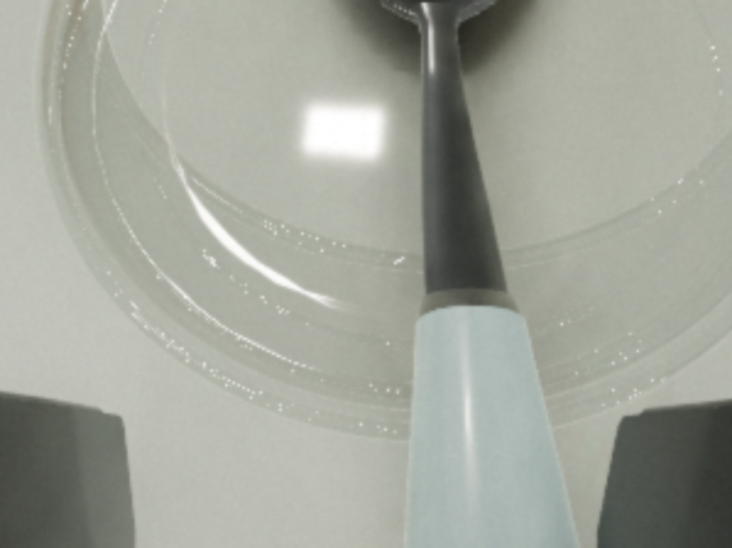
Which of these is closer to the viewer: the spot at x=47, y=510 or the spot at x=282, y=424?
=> the spot at x=47, y=510
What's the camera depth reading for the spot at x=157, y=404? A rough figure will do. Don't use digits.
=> six inches
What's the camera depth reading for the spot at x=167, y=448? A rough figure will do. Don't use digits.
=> six inches
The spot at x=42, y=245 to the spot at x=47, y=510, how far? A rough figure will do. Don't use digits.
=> four inches
